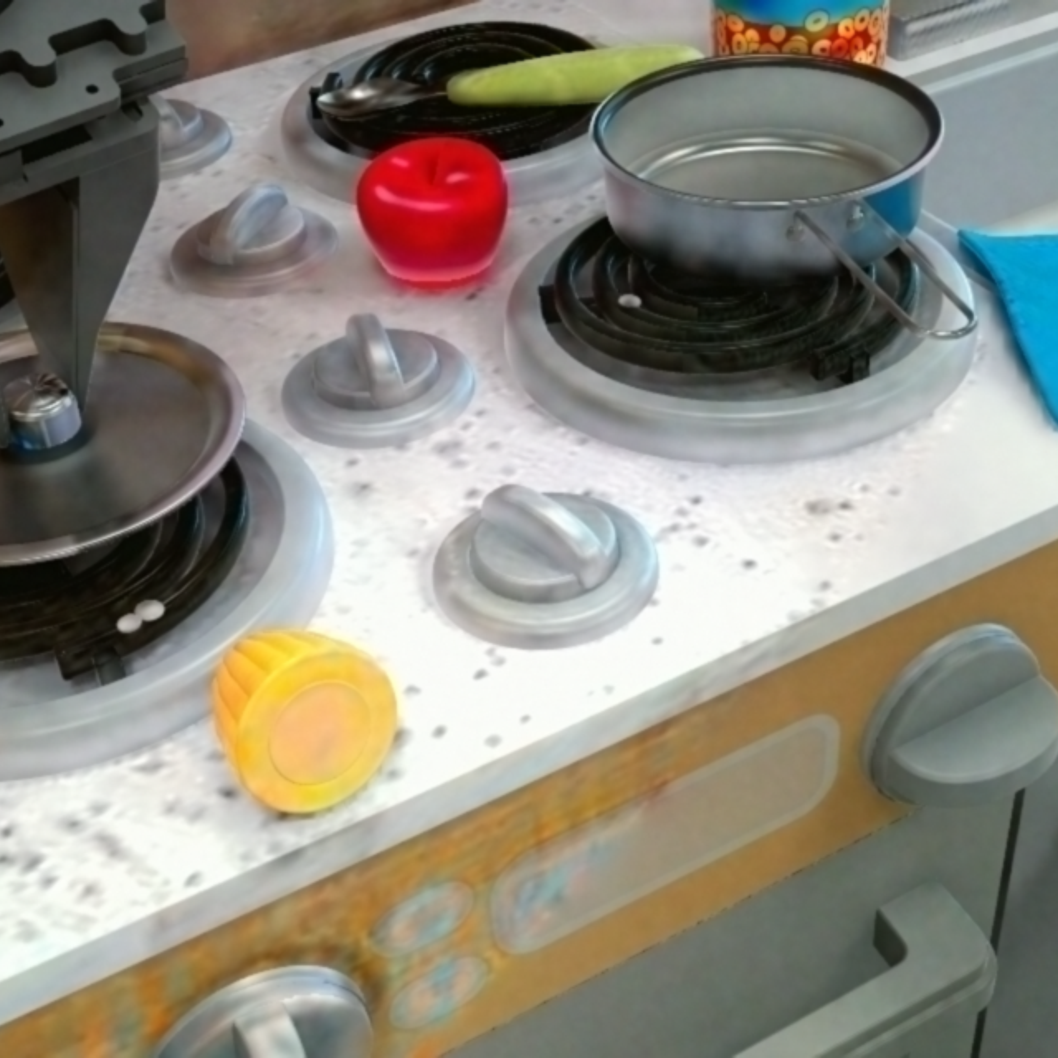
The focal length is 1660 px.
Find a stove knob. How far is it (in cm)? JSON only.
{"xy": [276, 225], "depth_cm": 52.4}
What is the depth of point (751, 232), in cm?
44.2
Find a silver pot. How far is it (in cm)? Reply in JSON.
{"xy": [797, 154], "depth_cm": 51.6}
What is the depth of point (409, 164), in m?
0.500
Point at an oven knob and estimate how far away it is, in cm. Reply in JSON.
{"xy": [984, 705], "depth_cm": 42.7}
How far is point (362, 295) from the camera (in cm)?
50.9
